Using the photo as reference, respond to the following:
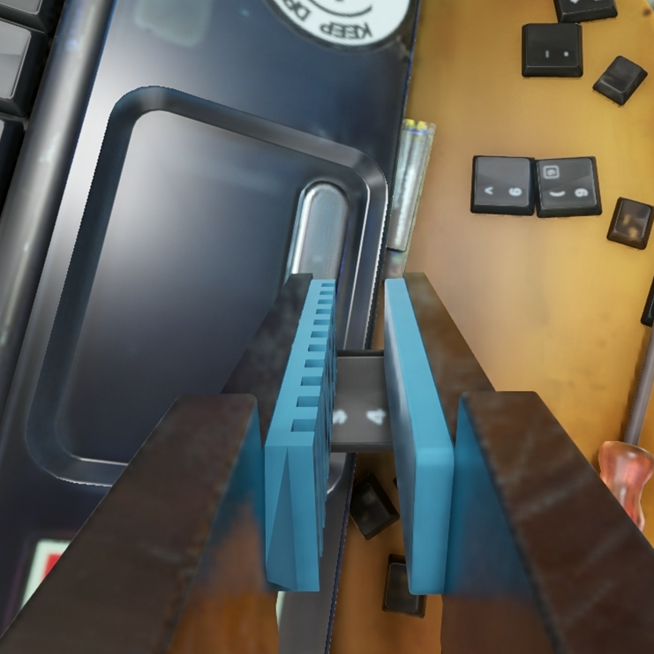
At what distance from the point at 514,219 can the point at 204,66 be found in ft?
0.292

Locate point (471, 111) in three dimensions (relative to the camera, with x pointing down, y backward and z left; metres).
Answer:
(-0.065, -0.153, -0.044)

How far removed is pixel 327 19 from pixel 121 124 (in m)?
0.054

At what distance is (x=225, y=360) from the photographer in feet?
0.354

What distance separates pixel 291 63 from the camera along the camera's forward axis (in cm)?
11.8

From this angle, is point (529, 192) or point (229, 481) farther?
point (529, 192)

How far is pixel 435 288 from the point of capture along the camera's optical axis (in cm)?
14.2

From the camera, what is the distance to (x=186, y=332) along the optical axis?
107 mm

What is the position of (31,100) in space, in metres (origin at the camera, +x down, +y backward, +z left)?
(-0.044, -0.105, 0.057)

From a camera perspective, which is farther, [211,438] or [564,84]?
[564,84]

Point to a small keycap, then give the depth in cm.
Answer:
(627,77), 14.5 cm

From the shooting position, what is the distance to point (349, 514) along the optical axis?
5.14 inches

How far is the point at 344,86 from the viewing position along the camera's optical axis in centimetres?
12.0

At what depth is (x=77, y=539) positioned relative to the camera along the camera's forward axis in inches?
1.00

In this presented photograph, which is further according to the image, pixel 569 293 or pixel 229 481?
pixel 569 293

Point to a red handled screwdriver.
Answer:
(620, 477)

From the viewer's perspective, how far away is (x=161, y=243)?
0.354 ft

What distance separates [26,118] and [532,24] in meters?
0.140

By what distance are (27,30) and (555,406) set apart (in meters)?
0.143
